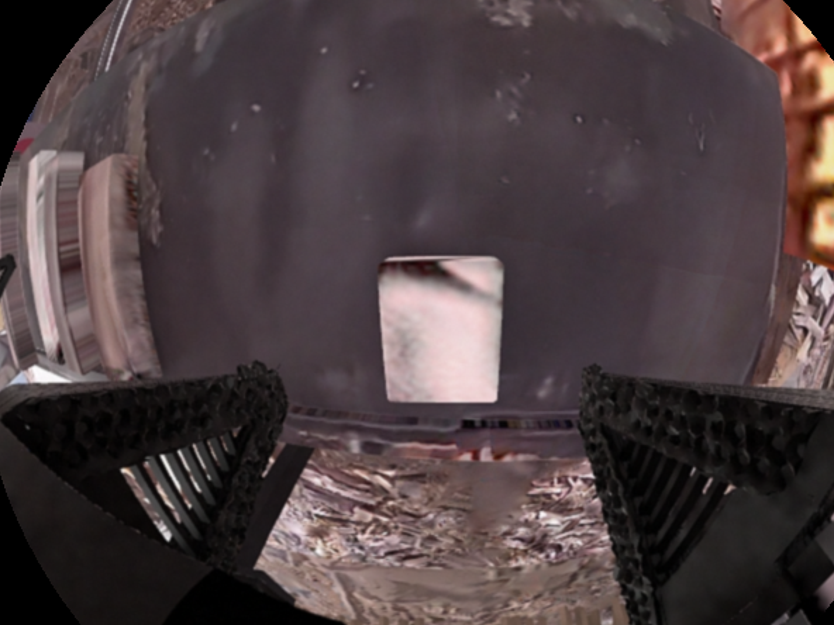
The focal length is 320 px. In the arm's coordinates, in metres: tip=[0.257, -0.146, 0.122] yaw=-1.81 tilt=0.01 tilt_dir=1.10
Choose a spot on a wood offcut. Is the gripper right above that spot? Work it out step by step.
Wood offcut: pixel (450, 363)
Where the gripper would land: (435, 332)
Gap right in the image ≈ 0.007 m
Gap up in the image ≈ -0.015 m
Image right, in the arm's axes = (cos(yaw), sin(yaw)) = (cos(-1.81), sin(-1.81)) = (-0.237, -0.972)
Image up, in the arm's axes = (-sin(yaw), cos(yaw)) = (0.972, -0.237)
Move = gap right × image right + gap up × image up = 0.007 × (-0.237, -0.972) + (-0.015) × (0.972, -0.237) = (-0.016, -0.003) m
Target = tip + move = (0.257, -0.146) + (-0.016, -0.003) = (0.241, -0.149) m
Distance to move = √((-0.016)² + (-0.003)²) = 0.016 m
Lined up (within 0.02 m)? 0.016 < 0.02, so yes
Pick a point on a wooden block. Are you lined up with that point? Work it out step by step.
Wooden block: pixel (97, 217)
Where the gripper would land: (435, 332)
Gap right in the image ≈ -0.236 m
Gap up in the image ≈ 0.082 m
Image right, in the arm's axes = (cos(yaw), sin(yaw)) = (cos(-1.81), sin(-1.81)) = (-0.237, -0.972)
Image up, in the arm's axes = (-sin(yaw), cos(yaw)) = (0.972, -0.237)
Move = gap right × image right + gap up × image up = -0.236 × (-0.237, -0.972) + 0.082 × (0.972, -0.237) = (0.136, 0.210) m
Target = tip + move = (0.257, -0.146) + (0.136, 0.210) = (0.393, 0.064) m
Distance to move = √(0.136² + 0.210²) = 0.250 m
Lined up (within 0.02 m)? 0.250 ≥ 0.02, so no
